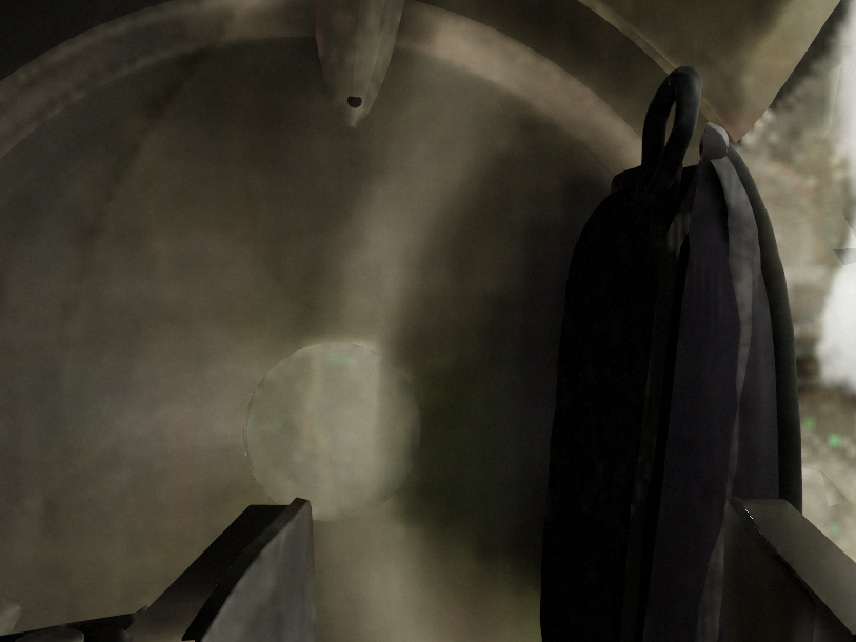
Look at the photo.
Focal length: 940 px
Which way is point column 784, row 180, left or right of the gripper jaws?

Confirmed: right.

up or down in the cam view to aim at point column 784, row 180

Up, toward point column 784, row 180.

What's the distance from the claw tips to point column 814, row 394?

About 141 millimeters.

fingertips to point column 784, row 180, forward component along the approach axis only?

I'd say 178 millimeters.

